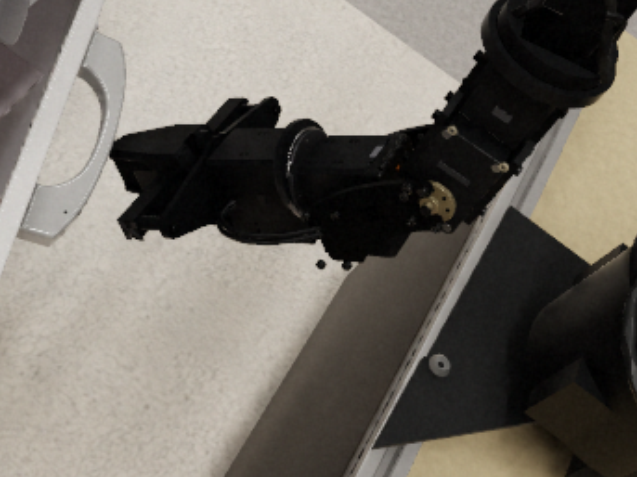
Could you work out the distance between the point at (65, 373) and the oven door at (19, 206)? Round it. Tell me briefly. Around 0.42 metres, point to point.
The point at (381, 21) is how far from the point at (69, 464)? Round it. Tell me briefly. 0.63 metres or so.
how far is the point at (474, 370) from the point at (585, 236) in real life
Round it. Tell me briefly. Around 0.15 metres, point to point.
camera to the point at (69, 464) longer than camera to the oven door at (19, 206)? (yes/no) yes
which one closer to camera, the point at (474, 370) or the point at (262, 464)? Answer in a sentence. The closer one is the point at (474, 370).
The point at (623, 218) is how far from the point at (262, 464)? Round it. Tell me briefly. Best guess: 0.28 metres.
Please tell me the depth of the point at (65, 373) as seen from the camera. Round it. Answer in a sentence. It's roughly 0.84 metres from the lens.
For the point at (585, 236) and the point at (381, 21), whose distance to the camera is larger? Answer in a sentence. The point at (381, 21), it's more distant.
